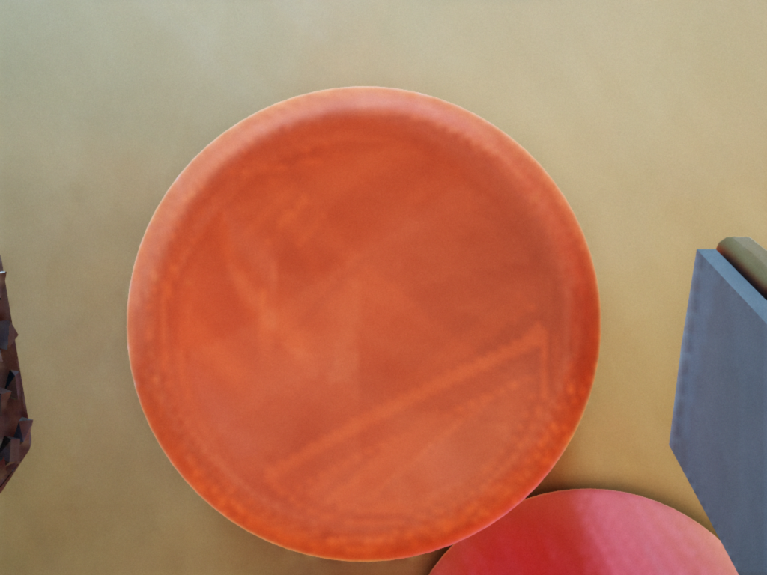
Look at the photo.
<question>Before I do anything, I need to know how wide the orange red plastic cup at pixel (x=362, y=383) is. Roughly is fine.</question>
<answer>0.05 metres.</answer>
